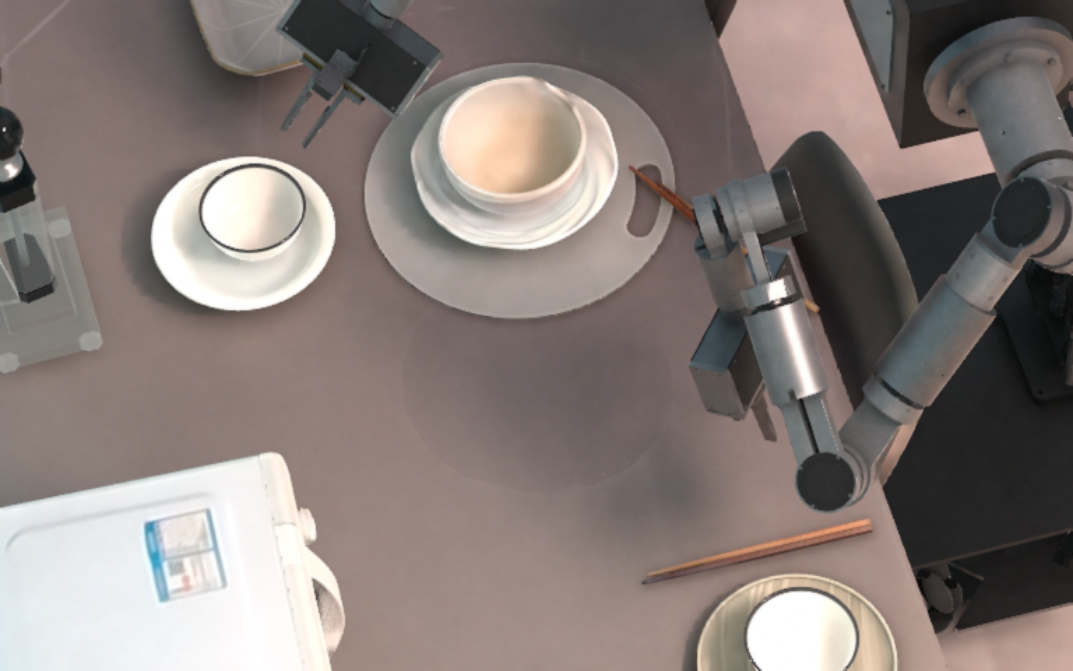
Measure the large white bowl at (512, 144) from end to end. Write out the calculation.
True size ≈ 15.9 cm
Opposite edges: (437, 146), (585, 146)
Apparent size = 585 - 437 = 148 px
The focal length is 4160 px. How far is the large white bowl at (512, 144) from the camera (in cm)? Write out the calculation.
Depth = focal length · true size / apparent size = 4160 · 15.9 / 148 = 446.9 cm
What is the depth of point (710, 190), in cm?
454.3
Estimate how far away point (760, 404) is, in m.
4.197
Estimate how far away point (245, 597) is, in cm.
397.8
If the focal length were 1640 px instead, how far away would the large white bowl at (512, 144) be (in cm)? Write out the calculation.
Depth = focal length · true size / apparent size = 1640 · 15.9 / 148 = 176.2 cm
